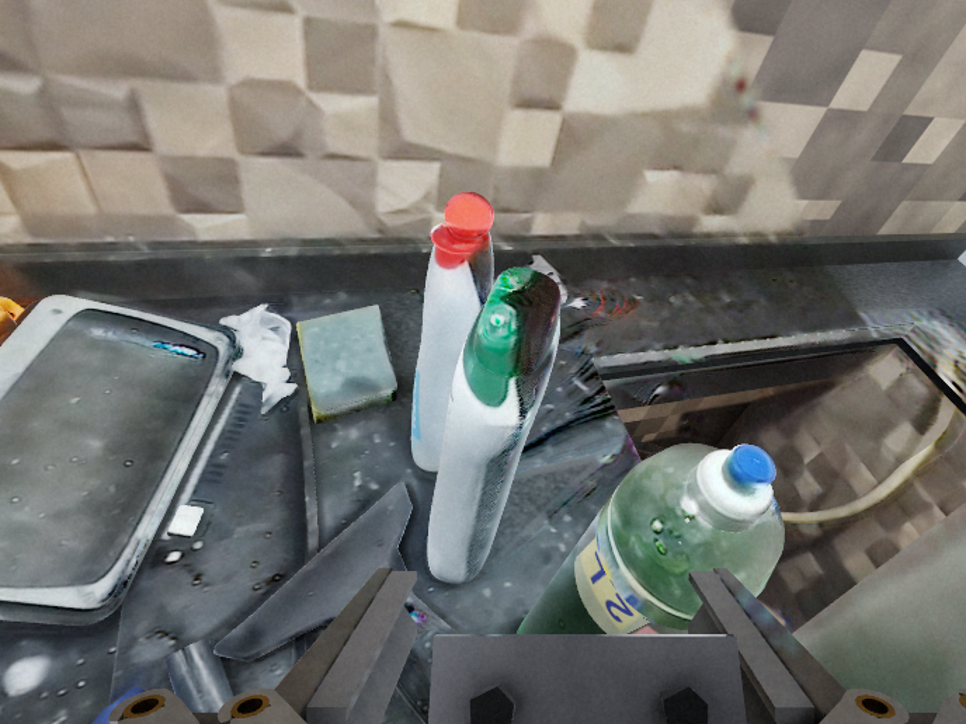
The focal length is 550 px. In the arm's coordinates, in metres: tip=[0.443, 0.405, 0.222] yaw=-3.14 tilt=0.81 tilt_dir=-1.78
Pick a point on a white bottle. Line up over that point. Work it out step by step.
White bottle: at (530, 307)
Going straight down, the gripper lands at: (464, 721)
Error right in the picture ≈ -0.011 m, after correcting for the viewing angle (in raw pixels, the point is right of the landing spot)
Error up in the picture ≈ 0.115 m
Picture right, in the arm's axes = (cos(yaw), sin(yaw)) = (cos(-3.14), sin(-3.14)) = (-1.000, -0.002)
Picture up, in the arm's axes = (-sin(yaw), cos(yaw)) = (0.002, -1.000)
Move = error right * picture right + error up * picture up = -0.011 * (-1.000, -0.002) + 0.115 * (0.002, -1.000) = (0.011, -0.115) m
Goal = tip + move = (0.443, 0.405) + (0.011, -0.115) = (0.454, 0.290) m
Length of the move = sqrt(0.011^2 + (-0.115)^2) = 0.116 m
Lined up before moving (within 0.02 m)? 0.116 >= 0.02, so no
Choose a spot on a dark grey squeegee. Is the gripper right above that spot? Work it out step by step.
Dark grey squeegee: at (318, 605)
Going straight down, the gripper lands at: (464, 721)
Error right in the picture ≈ -0.109 m
Error up in the picture ≈ 0.065 m
Picture right, in the arm's axes = (cos(yaw), sin(yaw)) = (cos(-3.14), sin(-3.14)) = (-1.000, -0.002)
Picture up, in the arm's axes = (-sin(yaw), cos(yaw)) = (0.002, -1.000)
Move = error right * picture right + error up * picture up = -0.109 * (-1.000, -0.002) + 0.065 * (0.002, -1.000) = (0.109, -0.065) m
Goal = tip + move = (0.443, 0.405) + (0.109, -0.065) = (0.552, 0.340) m
Length of the move = sqrt(0.109^2 + (-0.065)^2) = 0.127 m
Lined up (within 0.02 m)? 0.127 >= 0.02, so no
